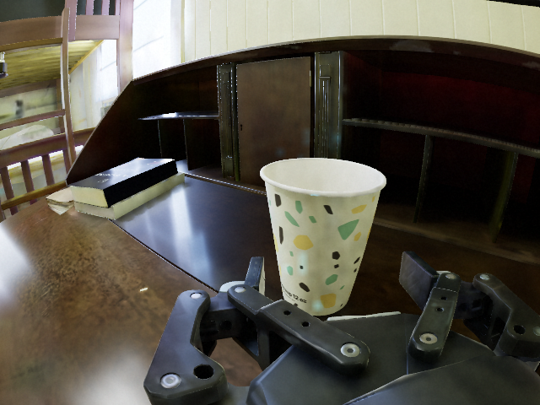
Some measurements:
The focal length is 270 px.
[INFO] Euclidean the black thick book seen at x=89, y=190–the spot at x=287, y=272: 35.3 centimetres
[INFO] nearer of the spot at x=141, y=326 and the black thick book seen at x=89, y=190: the spot at x=141, y=326
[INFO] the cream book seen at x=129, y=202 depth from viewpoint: 39.9 centimetres
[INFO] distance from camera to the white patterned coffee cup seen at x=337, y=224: 16.0 centimetres
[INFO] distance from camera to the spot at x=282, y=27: 64.6 centimetres
